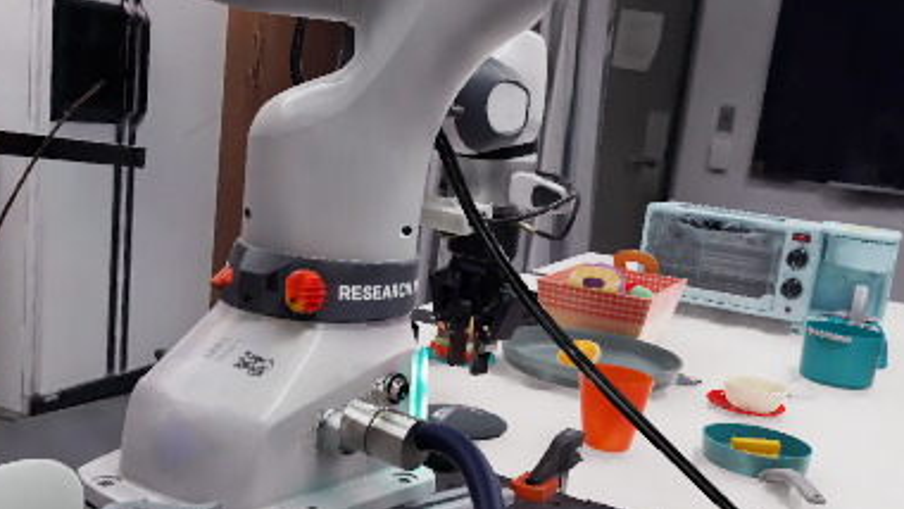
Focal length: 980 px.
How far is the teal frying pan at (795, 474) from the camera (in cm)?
103.2
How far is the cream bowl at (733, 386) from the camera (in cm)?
118.9
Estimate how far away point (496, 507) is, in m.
0.468
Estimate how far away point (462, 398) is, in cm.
116.8
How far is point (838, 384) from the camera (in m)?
1.437
